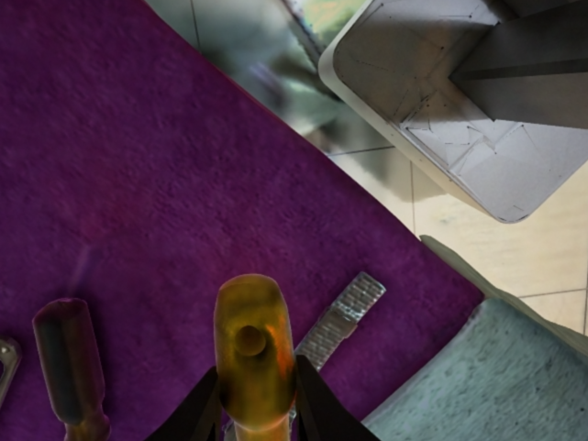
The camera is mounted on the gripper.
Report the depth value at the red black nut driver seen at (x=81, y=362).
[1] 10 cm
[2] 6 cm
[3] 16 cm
[3] 16 cm
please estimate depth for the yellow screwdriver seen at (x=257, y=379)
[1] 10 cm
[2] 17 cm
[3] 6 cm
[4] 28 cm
[1] 10 cm
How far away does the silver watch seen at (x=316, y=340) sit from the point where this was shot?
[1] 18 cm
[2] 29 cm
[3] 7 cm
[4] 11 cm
[1] 18 cm
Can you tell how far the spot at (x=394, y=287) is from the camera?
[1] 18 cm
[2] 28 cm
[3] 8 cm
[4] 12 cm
[1] 18 cm
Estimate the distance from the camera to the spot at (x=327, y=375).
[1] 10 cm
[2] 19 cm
[2] 19 cm
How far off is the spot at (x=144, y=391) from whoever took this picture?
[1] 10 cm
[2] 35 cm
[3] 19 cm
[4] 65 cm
[3] 19 cm
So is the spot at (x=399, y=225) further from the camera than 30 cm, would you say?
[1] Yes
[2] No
[2] No
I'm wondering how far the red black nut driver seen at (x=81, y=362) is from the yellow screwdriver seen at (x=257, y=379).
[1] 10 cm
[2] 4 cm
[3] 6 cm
[1] 10 cm
